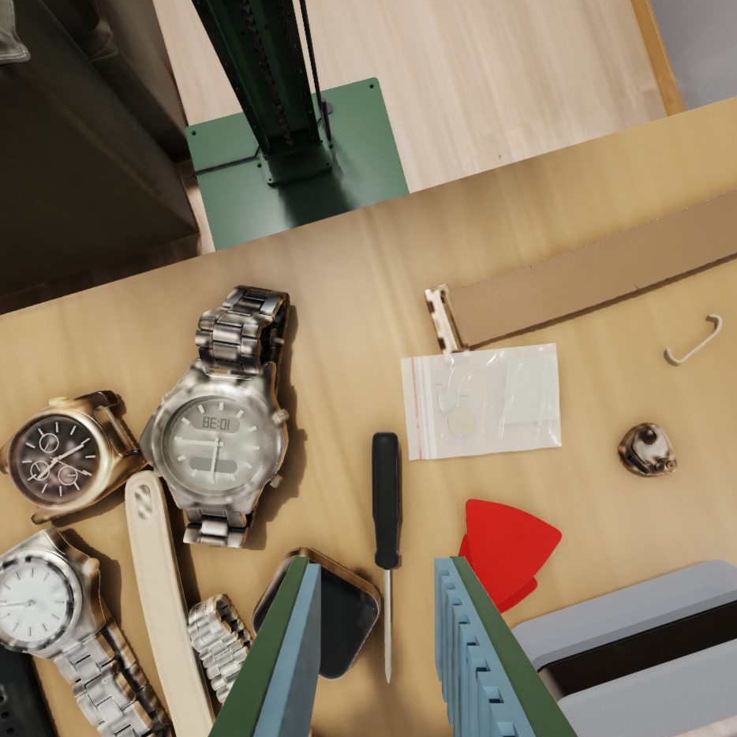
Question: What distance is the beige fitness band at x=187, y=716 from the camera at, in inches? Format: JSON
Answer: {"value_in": 4.1}

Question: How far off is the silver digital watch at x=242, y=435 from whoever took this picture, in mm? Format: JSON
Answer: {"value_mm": 93}

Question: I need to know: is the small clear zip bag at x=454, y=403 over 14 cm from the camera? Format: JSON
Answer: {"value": false}

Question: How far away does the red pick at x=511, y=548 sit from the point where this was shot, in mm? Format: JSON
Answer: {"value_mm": 110}

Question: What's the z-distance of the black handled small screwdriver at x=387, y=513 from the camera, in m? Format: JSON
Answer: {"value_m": 0.102}

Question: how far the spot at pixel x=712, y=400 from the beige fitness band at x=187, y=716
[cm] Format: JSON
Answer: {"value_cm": 23.4}

